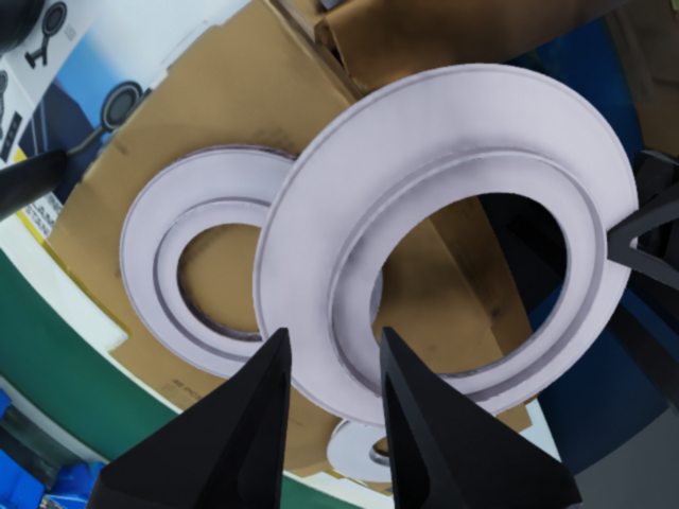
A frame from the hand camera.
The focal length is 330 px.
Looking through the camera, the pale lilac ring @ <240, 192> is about 20 centimetres away.
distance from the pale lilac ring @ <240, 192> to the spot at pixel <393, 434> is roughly 16 centimetres
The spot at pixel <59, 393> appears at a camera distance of 33 centimetres.
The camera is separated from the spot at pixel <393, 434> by 9 centimetres.
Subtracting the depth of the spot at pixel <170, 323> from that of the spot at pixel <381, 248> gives -12 centimetres.
